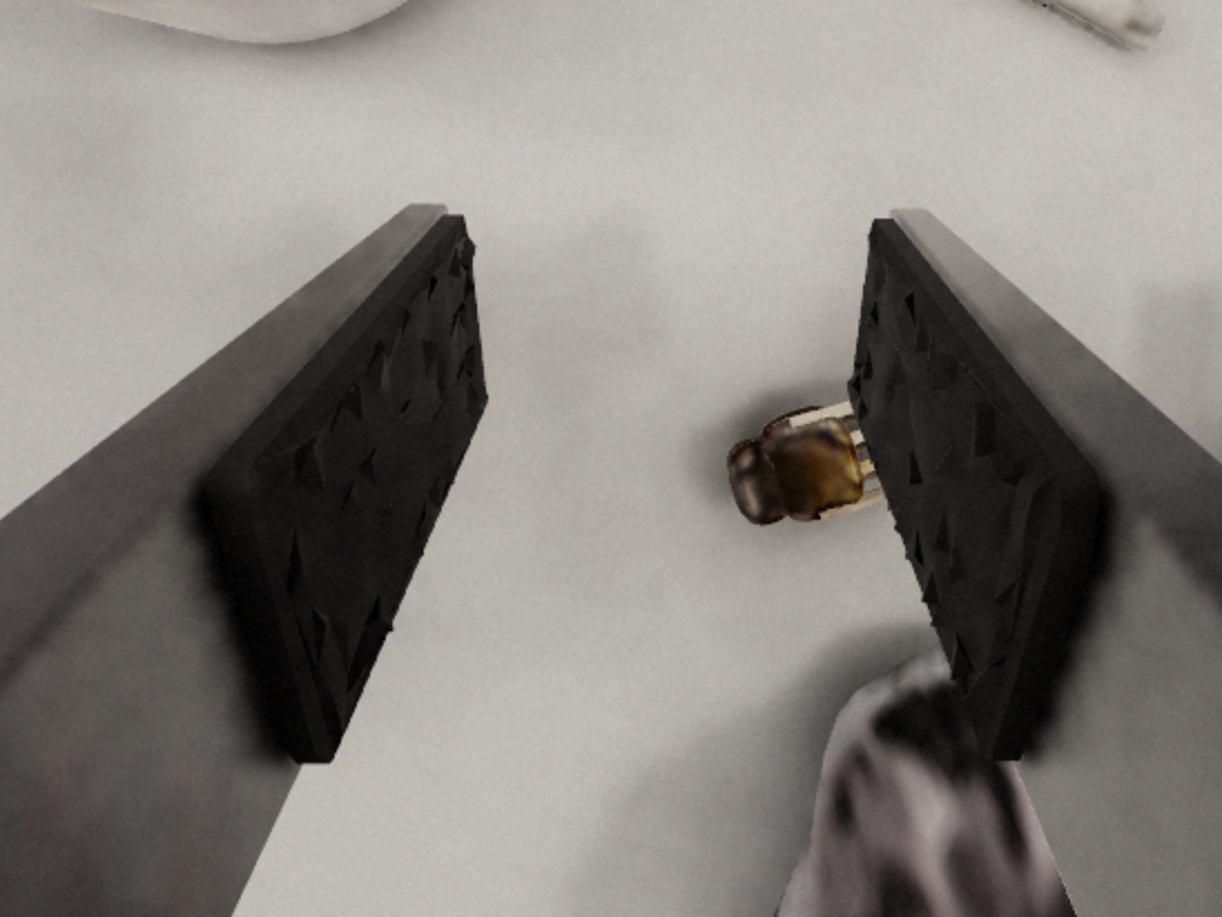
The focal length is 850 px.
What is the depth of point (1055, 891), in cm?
10.8
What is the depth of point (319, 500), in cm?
5.2
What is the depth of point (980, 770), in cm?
12.4
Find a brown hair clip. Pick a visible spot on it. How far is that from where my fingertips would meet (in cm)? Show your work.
Where the fingertips would meet: pixel (669, 312), depth ≈ 9.4 cm
Brown hair clip: pixel (783, 462), depth ≈ 13.5 cm
Ahead = object depth - fingertip depth = 13.5 - 9.4 = 4.1 cm
Right of the fingertips ≈ 1.7 cm
Down from the fingertips ≈ 1.8 cm
Straight-line distance = √(ahead² + right² + down²) = √(4.1² + 1.7² + 1.8²) = 4.8 cm
